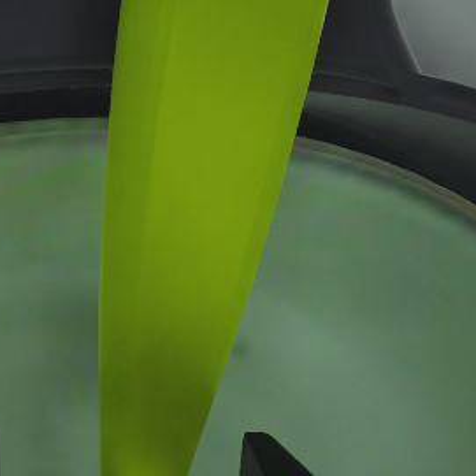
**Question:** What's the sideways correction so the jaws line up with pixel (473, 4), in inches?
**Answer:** Should be 1.7in right.

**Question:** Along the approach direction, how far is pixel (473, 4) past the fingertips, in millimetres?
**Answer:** 25mm forward.

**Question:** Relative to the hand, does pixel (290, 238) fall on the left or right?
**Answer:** From what I can see, right.

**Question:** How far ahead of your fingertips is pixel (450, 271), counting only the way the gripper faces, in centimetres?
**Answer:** Roughly 1.3cm.

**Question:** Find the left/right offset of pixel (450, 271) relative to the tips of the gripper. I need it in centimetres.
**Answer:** From here, 4.1cm right.

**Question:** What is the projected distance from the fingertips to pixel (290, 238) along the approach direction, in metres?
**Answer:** Roughly 0.011m ahead of the tips.

